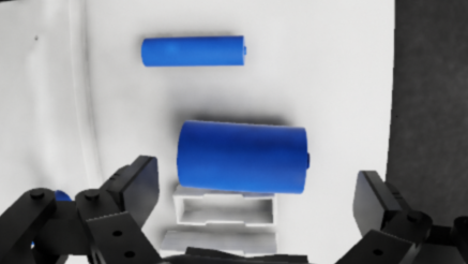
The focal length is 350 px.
The thick blue cylinder at x=200, y=166: how wide? Roughly is fine. Answer: Around 3 centimeters.
How long is the thick blue cylinder at x=200, y=166 in reality? Roughly is fine. Answer: Around 6 centimeters.
How far is the thick blue cylinder at x=200, y=166 located from the thin blue cylinder at x=187, y=46? Roughly is fine. Answer: Around 6 centimeters.
Could you estimate how far the thin blue cylinder at x=187, y=46 is from the camera? Roughly is fine. Answer: Around 15 centimeters.
